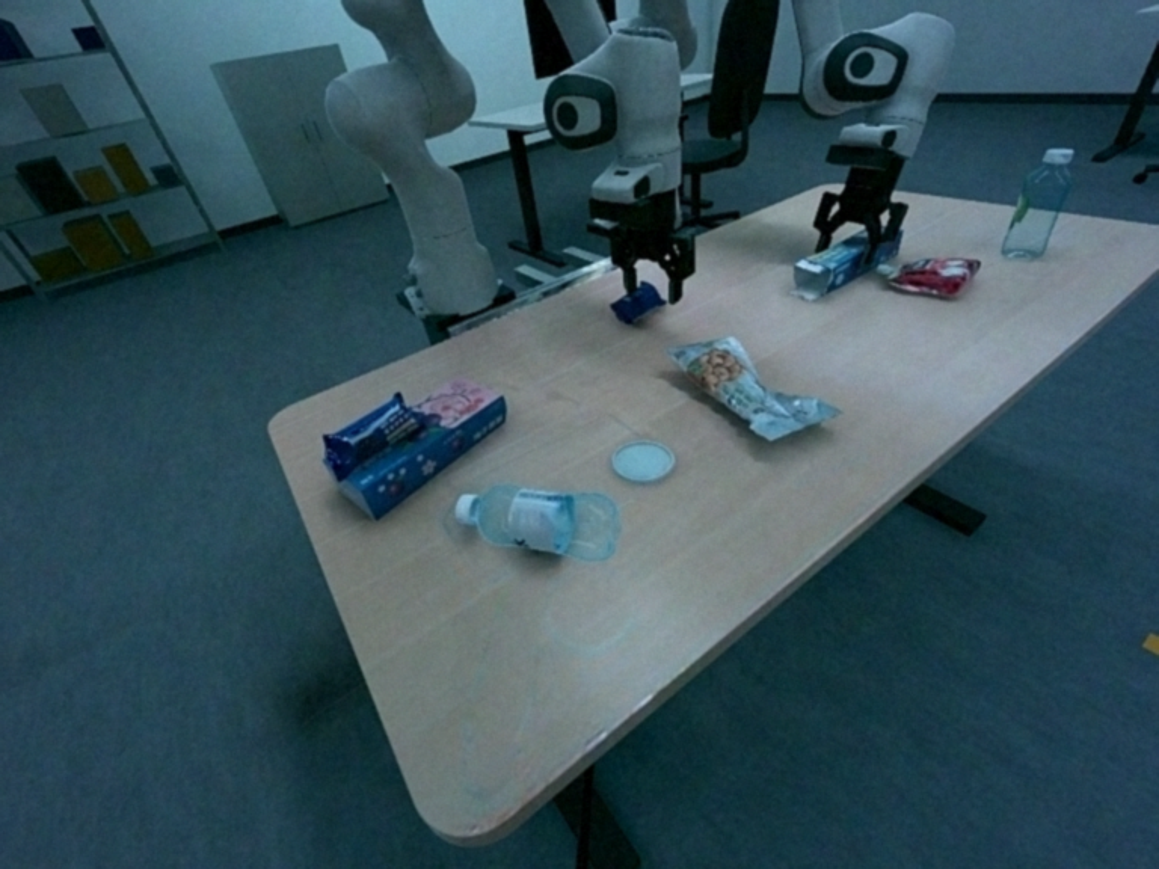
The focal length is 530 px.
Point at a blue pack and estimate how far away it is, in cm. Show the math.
Location: (643, 293)
Edges: (618, 320), (657, 289)
Size in the image = √((657 - 618)² + (320 - 289)²) = 50 px
Physical size ≈ 8.3 cm
Distance = focal length × physical size / size in the image = 530 × 8.3 / 50 = 88.0 cm
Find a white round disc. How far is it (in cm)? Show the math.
Location: (625, 457)
Edges: (611, 461), (675, 461)
Size in the image = 675 - 611 = 64 px
Physical size ≈ 7.4 cm
Distance = focal length × physical size / size in the image = 530 × 7.4 / 64 = 61.3 cm
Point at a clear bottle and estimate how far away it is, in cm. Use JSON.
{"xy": [1026, 218], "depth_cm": 85.2}
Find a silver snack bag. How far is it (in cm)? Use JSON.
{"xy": [714, 374], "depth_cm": 67.6}
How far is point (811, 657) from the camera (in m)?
1.119
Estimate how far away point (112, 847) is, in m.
1.013
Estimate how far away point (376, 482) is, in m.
0.579
